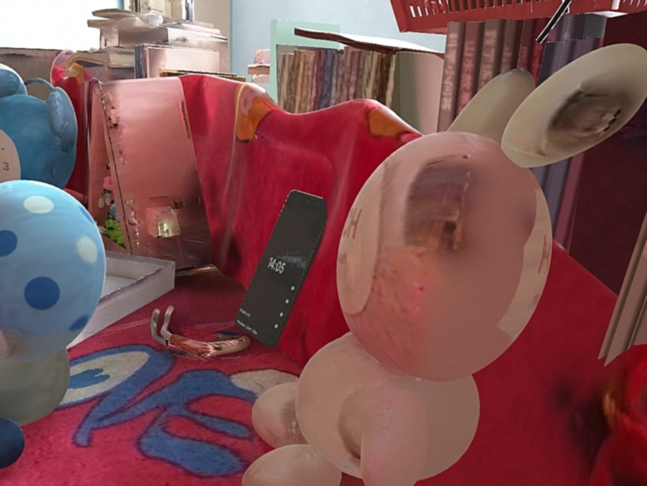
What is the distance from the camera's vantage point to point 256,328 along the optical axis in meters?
0.597

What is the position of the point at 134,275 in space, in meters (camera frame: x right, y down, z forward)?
(-0.220, 0.038, 0.730)

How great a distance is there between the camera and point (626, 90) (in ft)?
0.948

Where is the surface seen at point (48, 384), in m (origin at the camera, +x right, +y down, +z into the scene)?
(-0.193, 0.099, 0.441)

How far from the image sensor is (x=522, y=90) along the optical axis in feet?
1.402

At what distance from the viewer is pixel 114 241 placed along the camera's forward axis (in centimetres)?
80.3

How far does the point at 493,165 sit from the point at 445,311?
80 millimetres

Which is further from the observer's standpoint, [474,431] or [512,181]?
[474,431]

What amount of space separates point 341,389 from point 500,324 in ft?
0.316

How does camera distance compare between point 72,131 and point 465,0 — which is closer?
point 465,0

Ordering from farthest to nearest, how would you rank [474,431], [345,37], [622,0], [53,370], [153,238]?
1. [153,238]
2. [345,37]
3. [53,370]
4. [622,0]
5. [474,431]

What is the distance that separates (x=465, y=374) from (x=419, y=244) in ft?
0.285

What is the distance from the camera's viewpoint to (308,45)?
76.5cm

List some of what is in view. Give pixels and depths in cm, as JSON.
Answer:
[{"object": "dark smartphone", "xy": [290, 261], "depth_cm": 59.3}, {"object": "curved strap", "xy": [172, 338], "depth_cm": 54.8}, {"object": "thin warped strip", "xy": [352, 39], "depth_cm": 64.0}]

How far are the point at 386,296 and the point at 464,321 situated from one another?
0.134 ft

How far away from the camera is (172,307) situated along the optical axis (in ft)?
2.146

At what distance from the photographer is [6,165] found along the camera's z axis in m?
0.894

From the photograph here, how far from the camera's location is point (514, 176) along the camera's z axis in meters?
0.325
